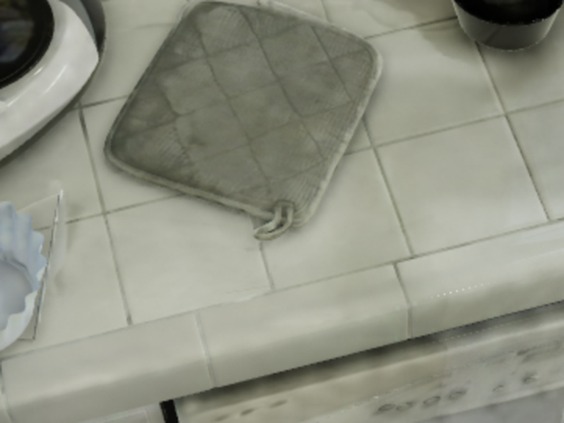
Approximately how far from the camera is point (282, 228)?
4.327 ft

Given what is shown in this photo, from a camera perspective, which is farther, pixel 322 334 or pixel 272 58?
pixel 272 58

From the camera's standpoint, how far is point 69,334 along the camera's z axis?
1.289m

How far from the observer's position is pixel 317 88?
4.553 ft

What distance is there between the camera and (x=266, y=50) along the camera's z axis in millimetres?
1415

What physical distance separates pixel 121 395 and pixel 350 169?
26.1cm

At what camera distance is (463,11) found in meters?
1.385

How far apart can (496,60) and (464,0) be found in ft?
0.190

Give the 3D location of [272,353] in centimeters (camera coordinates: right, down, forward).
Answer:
(-0.7, 10.9, 128.9)

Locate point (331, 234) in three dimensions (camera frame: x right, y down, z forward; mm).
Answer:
(39, 18, 1323)

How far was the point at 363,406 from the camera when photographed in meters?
1.381

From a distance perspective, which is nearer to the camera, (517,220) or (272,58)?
(517,220)

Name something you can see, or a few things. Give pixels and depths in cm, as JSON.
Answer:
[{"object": "gray pot holder", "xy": [233, 83], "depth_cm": 139.8}, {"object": "black measuring cup", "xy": [502, 30], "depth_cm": 137.8}]

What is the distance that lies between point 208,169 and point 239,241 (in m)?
0.068

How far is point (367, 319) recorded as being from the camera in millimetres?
1283

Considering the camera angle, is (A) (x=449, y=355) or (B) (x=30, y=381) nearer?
(B) (x=30, y=381)

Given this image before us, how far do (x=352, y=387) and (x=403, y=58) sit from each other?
0.283m

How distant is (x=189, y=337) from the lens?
1278 millimetres
